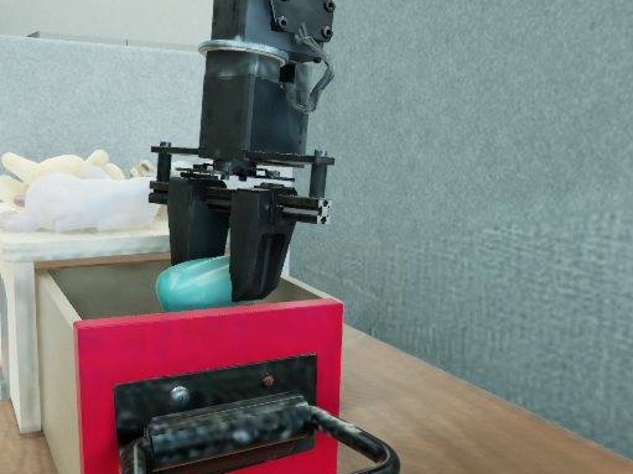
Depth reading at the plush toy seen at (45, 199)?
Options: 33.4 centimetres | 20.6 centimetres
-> 33.4 centimetres
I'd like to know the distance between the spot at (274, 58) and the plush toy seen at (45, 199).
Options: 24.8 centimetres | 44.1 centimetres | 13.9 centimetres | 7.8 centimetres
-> 13.9 centimetres
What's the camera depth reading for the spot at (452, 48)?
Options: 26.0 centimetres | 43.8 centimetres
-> 43.8 centimetres
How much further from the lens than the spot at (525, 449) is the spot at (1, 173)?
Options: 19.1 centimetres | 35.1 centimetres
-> 19.1 centimetres
